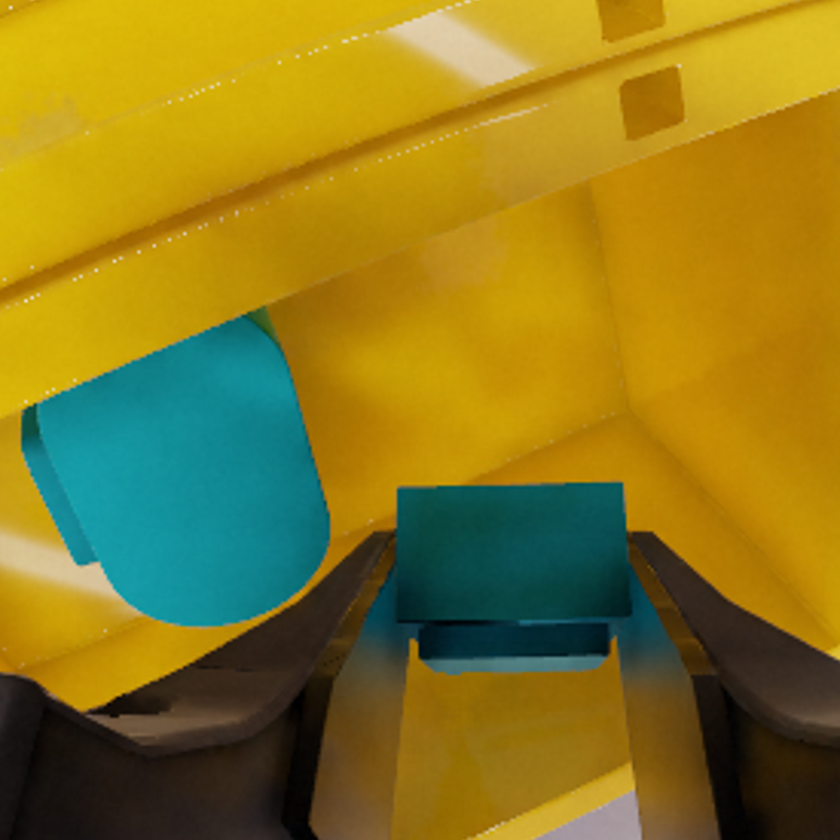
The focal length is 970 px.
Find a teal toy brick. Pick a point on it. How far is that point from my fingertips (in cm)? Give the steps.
Where the fingertips would meet: pixel (510, 521), depth: about 14.3 cm
Teal toy brick: pixel (539, 542), depth: about 13.0 cm
Forward = object depth - fingertip depth = 13.0 - 14.3 = -1.3 cm
Right of the fingertips: about 0.4 cm
Down from the fingertips: about 0.0 cm
Straight-line distance = sqrt(forward^2 + right^2 + down^2) = sqrt((-1.3)^2 + 0.4^2 + 0.0^2) = 1.4 cm
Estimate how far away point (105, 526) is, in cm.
13.8
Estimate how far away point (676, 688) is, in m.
0.094
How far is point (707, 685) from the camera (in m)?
0.085
